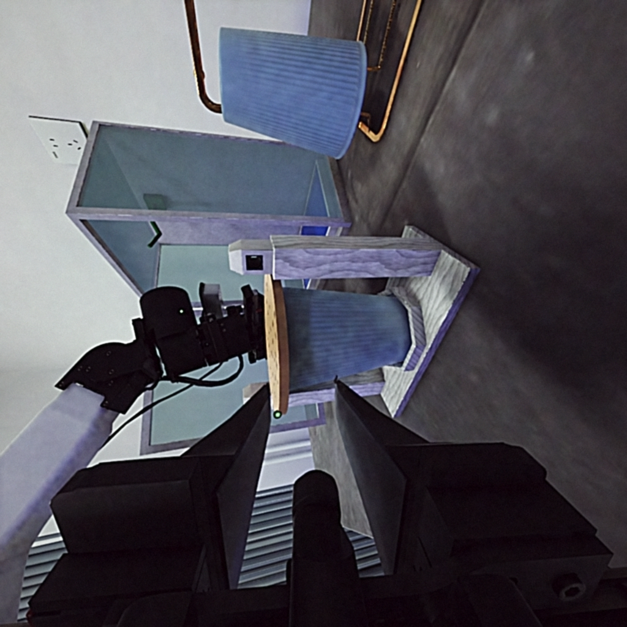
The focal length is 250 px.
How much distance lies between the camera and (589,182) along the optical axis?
0.337 feet

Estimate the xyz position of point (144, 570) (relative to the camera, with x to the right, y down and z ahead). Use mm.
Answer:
(-33, 51, 50)

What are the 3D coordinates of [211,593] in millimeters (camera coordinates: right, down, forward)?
(-18, 49, 45)

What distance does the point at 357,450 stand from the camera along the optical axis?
98 mm

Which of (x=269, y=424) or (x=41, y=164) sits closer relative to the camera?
(x=269, y=424)

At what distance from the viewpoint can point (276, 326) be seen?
145 mm

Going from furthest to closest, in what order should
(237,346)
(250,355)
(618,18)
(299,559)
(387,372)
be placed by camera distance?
(250,355) → (237,346) → (387,372) → (618,18) → (299,559)

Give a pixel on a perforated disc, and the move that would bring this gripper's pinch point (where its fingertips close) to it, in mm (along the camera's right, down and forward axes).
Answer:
[283, 384], offset (-12, 0, 15)

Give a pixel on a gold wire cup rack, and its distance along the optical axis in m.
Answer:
(190,11), 0.200 m

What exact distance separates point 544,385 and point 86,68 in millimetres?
798

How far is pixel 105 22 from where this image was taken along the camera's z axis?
16.92 inches

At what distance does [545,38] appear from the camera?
0.375 ft

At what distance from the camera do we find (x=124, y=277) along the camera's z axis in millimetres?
356

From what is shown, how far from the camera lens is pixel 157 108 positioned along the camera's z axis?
53.2cm

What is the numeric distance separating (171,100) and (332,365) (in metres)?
0.666

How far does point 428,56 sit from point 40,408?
5.731ft

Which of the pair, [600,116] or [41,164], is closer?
[600,116]

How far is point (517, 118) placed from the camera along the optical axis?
12.8 cm

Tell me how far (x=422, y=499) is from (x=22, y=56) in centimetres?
82.0

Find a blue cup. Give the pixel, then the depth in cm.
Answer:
[257, 76], 18.3 cm
